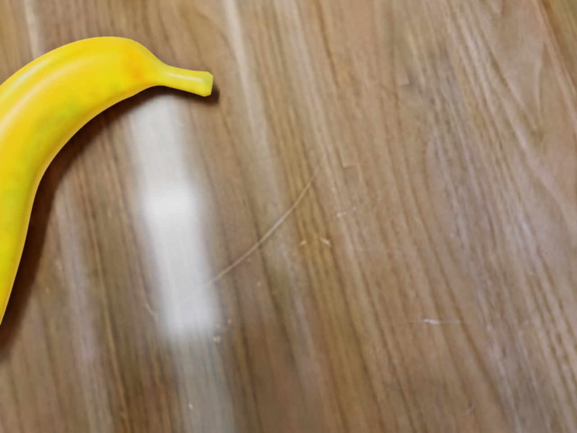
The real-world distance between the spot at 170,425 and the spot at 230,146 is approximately 5.6 inches.
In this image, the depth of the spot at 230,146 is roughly 10.4 inches.
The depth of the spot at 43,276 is 9.7 inches.
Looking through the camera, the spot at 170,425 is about 9.4 inches away.
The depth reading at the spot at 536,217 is 10.5 inches.
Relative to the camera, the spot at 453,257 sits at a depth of 10.3 inches.
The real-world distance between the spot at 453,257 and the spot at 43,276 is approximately 8.2 inches.
